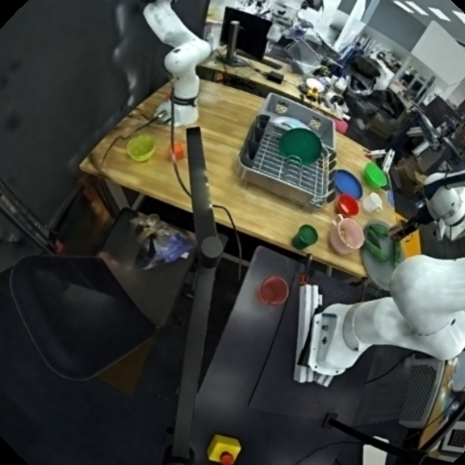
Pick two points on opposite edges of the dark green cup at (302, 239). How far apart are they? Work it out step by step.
Real span ≈ 10.0 cm
Endpoints: (294, 248), (314, 228)
Span in the image = sqrt((314 - 294)^2 + (248 - 228)^2) = 28 px
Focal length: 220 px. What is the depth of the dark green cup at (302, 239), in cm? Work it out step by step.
Depth = focal length * real span / span in the image = 220 * 10.0 / 28 = 78.6 cm
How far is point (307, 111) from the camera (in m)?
1.021
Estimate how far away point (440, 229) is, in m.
0.534
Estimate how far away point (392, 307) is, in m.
0.366
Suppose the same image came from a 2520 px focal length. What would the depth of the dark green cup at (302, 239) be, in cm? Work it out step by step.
Depth = focal length * real span / span in the image = 2520 * 10.0 / 28 = 900.0 cm
